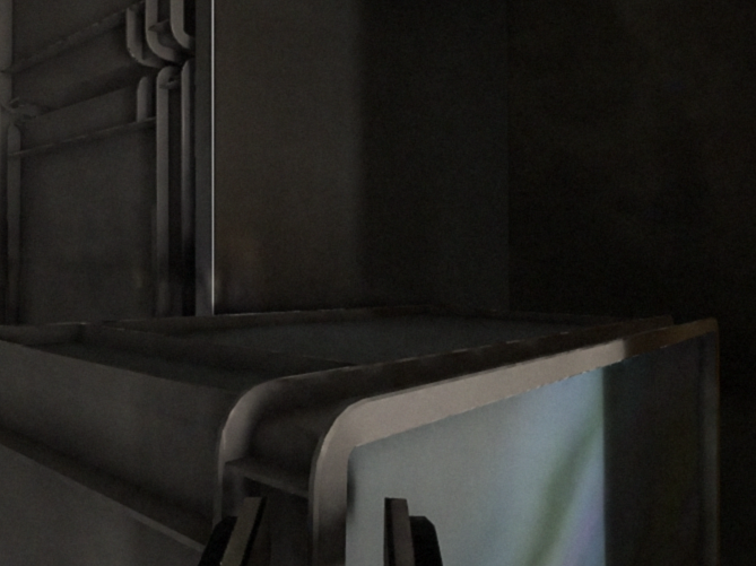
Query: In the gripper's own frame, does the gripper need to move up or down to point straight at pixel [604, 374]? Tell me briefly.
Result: Go down.
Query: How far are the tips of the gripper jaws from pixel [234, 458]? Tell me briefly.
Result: I'd put it at 37 mm.
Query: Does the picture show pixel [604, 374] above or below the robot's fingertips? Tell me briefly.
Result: In the picture, pixel [604, 374] is above the robot's fingertips.
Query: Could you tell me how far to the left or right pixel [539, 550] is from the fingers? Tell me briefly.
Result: Approximately 100 mm right.
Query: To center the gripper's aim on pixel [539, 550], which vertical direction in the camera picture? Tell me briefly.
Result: Down, in the camera frame.
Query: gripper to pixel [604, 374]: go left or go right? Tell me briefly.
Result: Right, I think.
